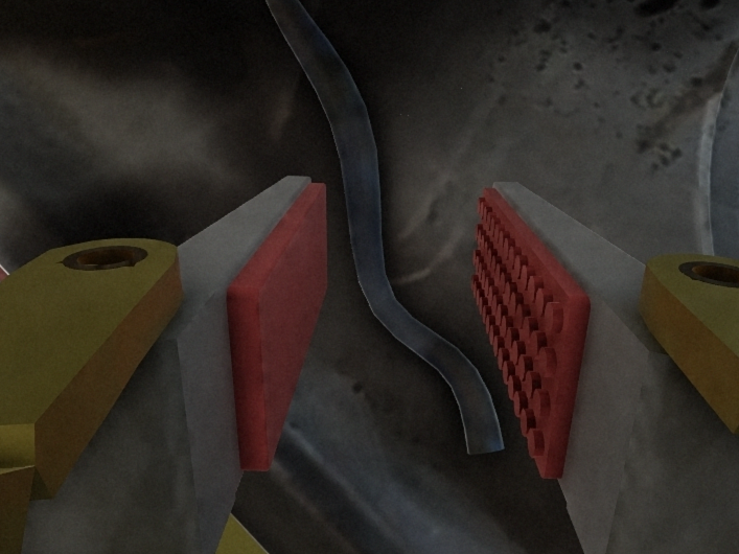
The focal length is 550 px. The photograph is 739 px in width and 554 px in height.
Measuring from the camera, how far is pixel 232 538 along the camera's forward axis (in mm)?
586

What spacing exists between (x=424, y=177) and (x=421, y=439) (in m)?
0.076

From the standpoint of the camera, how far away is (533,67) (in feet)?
0.539

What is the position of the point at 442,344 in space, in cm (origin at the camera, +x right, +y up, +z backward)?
(2.0, -1.8, -14.7)

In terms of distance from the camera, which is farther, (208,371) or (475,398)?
(475,398)

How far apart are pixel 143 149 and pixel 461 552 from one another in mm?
152

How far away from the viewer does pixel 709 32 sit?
15.8 cm

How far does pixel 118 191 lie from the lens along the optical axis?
0.579ft

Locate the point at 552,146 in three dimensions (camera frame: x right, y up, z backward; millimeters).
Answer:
(53, 38, -160)

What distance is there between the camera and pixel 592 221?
0.155m

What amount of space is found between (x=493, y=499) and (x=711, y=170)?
0.362 ft

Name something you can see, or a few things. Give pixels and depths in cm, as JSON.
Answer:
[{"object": "dark wavy strip", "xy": [442, 354], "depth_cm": 14.5}]

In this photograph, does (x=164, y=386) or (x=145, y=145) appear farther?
(x=145, y=145)

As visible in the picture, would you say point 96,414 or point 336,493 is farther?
point 336,493

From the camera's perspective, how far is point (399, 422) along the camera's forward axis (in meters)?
0.154

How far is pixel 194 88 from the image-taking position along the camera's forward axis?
0.589 feet

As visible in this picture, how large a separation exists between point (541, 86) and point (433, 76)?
0.032m

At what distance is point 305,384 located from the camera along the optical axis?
158 mm
